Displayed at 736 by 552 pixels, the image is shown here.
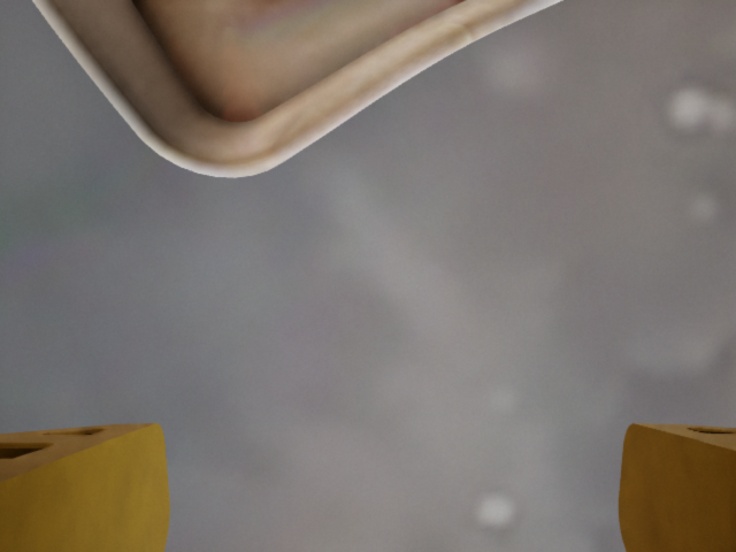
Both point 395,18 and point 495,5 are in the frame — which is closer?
point 495,5

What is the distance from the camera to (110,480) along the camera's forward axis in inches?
2.81

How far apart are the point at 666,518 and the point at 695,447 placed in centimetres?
1.2

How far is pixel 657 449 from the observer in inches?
3.17

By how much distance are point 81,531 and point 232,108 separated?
12.7cm

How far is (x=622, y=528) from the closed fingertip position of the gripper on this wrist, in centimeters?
3.0

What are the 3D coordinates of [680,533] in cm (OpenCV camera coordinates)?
(3.1, 2.6, 7.4)

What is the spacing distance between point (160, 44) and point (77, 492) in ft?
0.438

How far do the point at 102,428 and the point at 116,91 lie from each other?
74mm

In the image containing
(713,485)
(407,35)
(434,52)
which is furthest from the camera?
(407,35)

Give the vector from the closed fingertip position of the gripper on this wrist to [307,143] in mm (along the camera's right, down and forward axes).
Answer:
(-15, -48, 47)

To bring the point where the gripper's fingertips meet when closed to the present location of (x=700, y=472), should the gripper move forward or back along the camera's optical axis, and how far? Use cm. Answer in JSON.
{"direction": "back", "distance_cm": 2.3}

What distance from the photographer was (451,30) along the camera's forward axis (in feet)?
0.446

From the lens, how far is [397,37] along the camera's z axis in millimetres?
160

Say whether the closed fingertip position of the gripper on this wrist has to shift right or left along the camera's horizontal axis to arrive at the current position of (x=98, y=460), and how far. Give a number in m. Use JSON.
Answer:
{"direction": "left", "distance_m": 0.028}

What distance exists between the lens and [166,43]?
172mm

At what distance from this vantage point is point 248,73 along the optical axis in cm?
17.0

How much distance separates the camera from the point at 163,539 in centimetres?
9.0

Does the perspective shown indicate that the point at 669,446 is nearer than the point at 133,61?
Yes

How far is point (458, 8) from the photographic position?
0.153 meters

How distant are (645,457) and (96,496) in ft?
0.192

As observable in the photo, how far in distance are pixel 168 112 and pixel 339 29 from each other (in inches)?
1.65

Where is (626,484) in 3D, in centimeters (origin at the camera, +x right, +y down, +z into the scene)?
(3.2, 2.6, 9.1)

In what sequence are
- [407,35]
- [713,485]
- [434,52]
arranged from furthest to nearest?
[407,35]
[434,52]
[713,485]

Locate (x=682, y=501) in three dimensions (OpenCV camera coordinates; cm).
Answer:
(3.1, 2.2, 7.4)

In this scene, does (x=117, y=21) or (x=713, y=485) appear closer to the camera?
(x=713, y=485)

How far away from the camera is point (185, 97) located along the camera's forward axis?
0.170 metres
